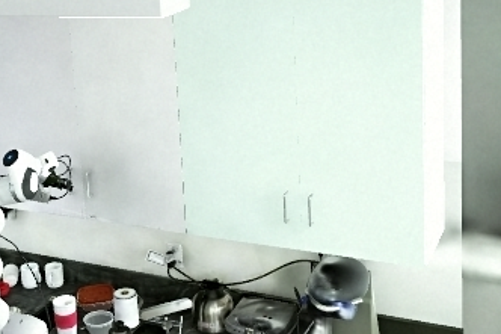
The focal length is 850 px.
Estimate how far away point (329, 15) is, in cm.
266.0
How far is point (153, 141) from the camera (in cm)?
306.5
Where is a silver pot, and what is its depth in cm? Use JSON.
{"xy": [205, 303], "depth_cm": 325.0}
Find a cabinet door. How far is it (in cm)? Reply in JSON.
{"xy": [144, 186], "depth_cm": 312.1}
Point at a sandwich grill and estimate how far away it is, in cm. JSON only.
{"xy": [279, 315], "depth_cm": 317.7}
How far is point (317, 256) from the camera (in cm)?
320.1
